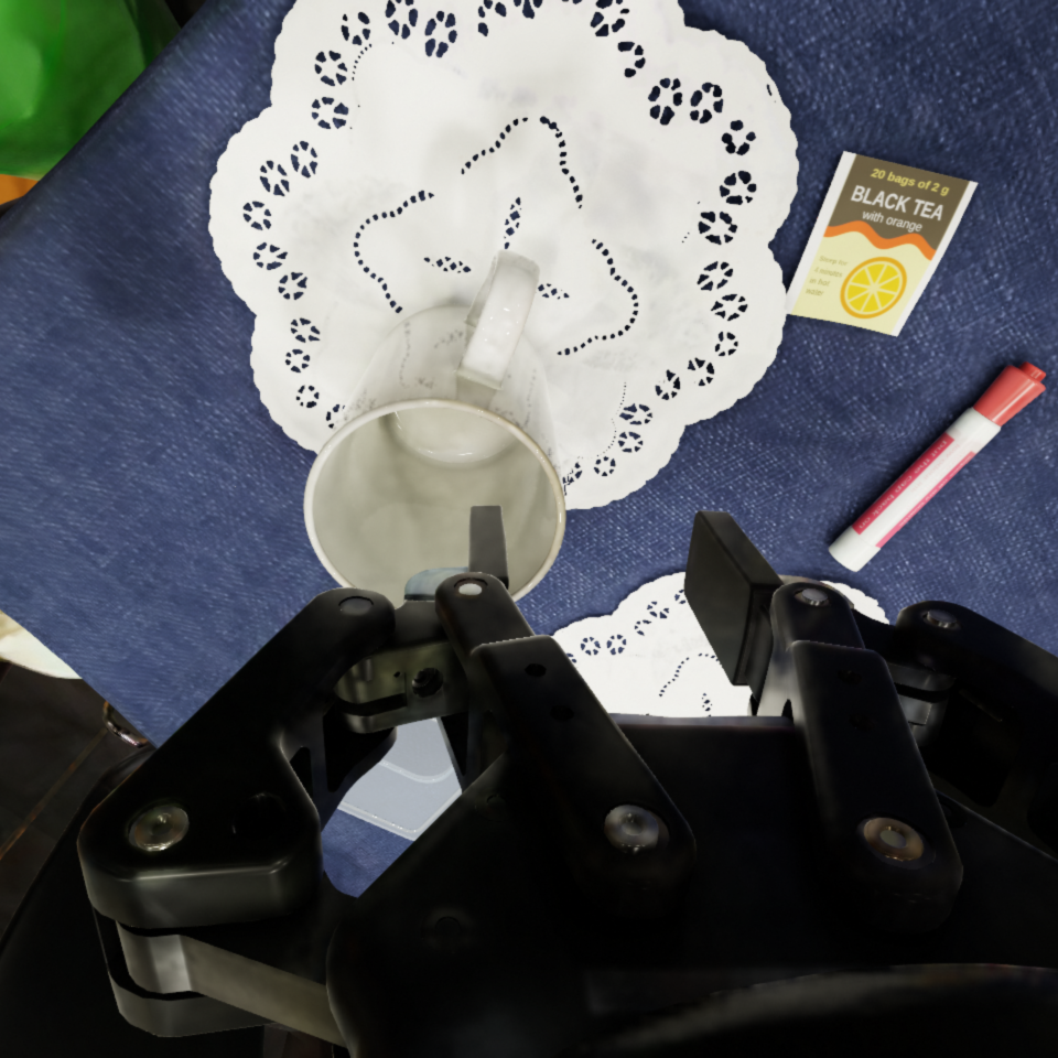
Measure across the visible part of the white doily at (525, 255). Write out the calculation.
Actual size: about 23.9 cm
Edge pixels: (216, 255), (772, 255)
Size in the image = 772 - 216 = 556 px
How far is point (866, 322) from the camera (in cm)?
32.9
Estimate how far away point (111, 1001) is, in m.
0.848
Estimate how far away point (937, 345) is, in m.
0.337
